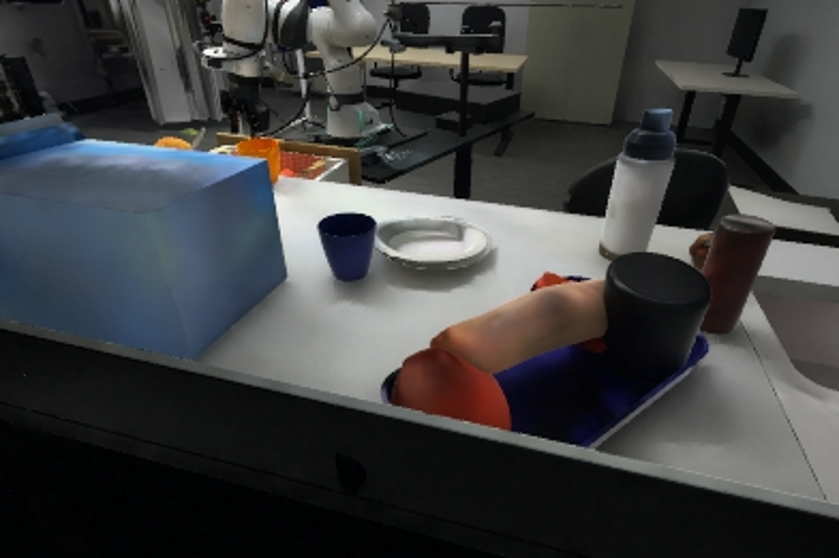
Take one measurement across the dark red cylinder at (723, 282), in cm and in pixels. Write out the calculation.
Physical size ≈ 15.1 cm
Edges: (704, 331), (751, 216)
Size in the image = sqrt((751 - 704)^2 + (331 - 216)^2) = 124 px
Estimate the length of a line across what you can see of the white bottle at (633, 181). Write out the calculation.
Physical size ≈ 7.5 cm
Edges: (614, 176), (665, 192)
Size in the image = sqrt((665 - 614)^2 + (192 - 176)^2) = 53 px
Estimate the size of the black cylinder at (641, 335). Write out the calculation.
Physical size ≈ 14.1 cm
Edges: (627, 380), (668, 256)
Size in the image = sqrt((668 - 627)^2 + (380 - 256)^2) = 131 px
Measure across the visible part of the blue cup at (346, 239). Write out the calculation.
Physical size ≈ 10.2 cm
Edges: (346, 212), (346, 281)
Size in the image = 281 - 212 = 69 px
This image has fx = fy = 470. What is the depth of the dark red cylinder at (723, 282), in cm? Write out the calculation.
Depth = focal length * physical size / size in the image = 470 * 15.1 / 124 = 57.2 cm
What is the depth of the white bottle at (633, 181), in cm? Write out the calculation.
Depth = focal length * physical size / size in the image = 470 * 7.5 / 53 = 66.5 cm
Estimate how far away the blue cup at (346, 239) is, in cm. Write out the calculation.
Depth = focal length * physical size / size in the image = 470 * 10.2 / 69 = 69.5 cm
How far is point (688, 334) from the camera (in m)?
0.467
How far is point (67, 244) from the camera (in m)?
0.471
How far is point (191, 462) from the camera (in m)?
0.424
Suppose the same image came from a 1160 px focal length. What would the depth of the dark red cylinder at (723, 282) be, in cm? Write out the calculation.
Depth = focal length * physical size / size in the image = 1160 * 15.1 / 124 = 141.3 cm
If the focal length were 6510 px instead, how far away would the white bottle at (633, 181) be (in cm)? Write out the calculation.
Depth = focal length * physical size / size in the image = 6510 * 7.5 / 53 = 921.2 cm
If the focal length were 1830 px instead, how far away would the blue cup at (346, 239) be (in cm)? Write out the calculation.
Depth = focal length * physical size / size in the image = 1830 * 10.2 / 69 = 270.5 cm
